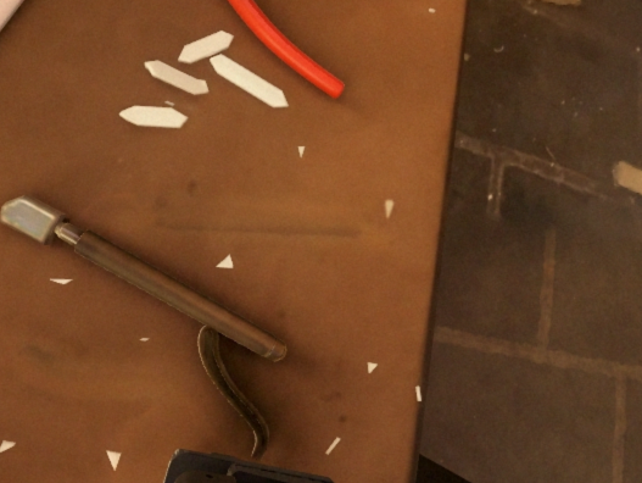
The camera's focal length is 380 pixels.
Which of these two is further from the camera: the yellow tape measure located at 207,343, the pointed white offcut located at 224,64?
the pointed white offcut
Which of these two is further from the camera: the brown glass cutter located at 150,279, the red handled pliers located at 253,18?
the red handled pliers
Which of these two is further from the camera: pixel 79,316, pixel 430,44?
pixel 430,44
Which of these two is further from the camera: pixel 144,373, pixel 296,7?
pixel 296,7
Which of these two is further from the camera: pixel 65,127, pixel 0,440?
pixel 65,127
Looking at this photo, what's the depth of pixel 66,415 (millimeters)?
about 179 millimetres
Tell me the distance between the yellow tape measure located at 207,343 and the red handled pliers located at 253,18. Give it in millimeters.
about 202 millimetres
